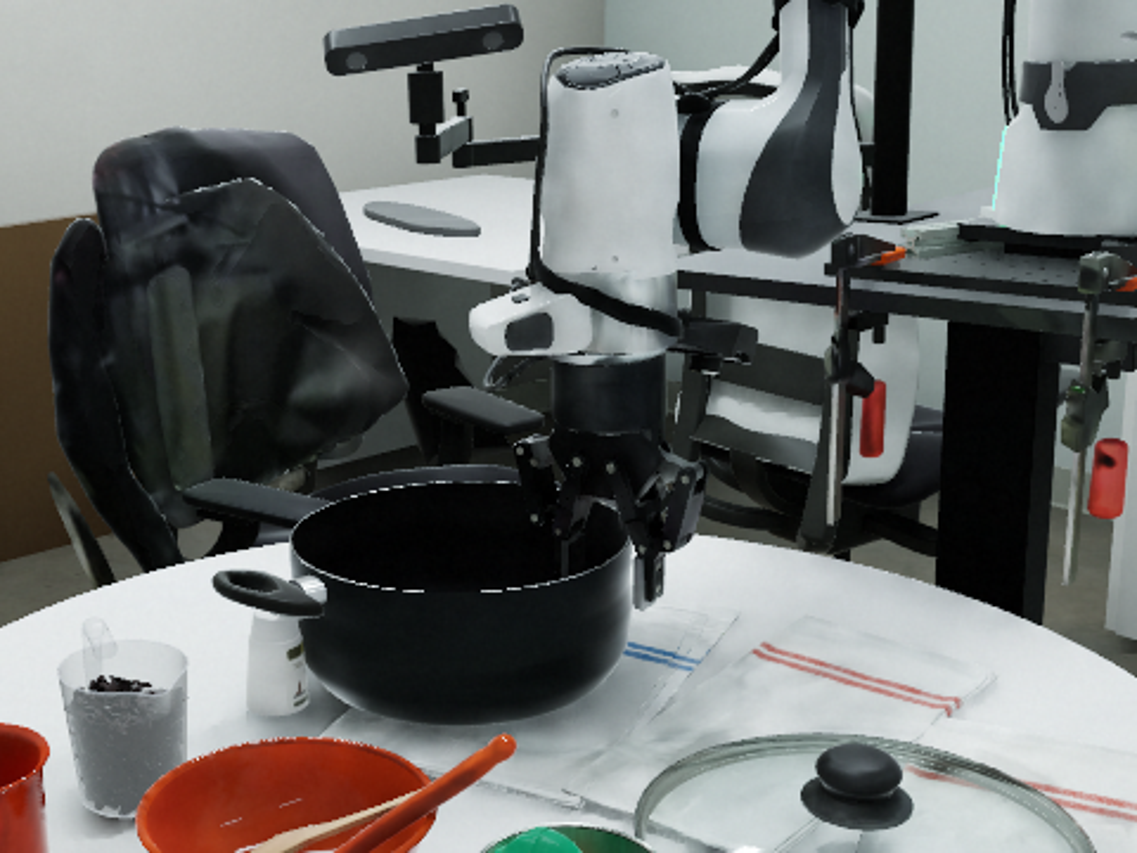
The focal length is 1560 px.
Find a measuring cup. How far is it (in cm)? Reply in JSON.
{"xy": [138, 738], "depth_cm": 92.7}
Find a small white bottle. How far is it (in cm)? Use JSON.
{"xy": [278, 655], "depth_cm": 106.6}
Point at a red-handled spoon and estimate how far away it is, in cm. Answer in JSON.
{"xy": [465, 780], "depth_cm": 81.6}
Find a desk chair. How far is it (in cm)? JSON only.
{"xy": [183, 349], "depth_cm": 218.5}
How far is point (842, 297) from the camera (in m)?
1.298
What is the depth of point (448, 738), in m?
1.028
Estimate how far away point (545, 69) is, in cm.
93.4
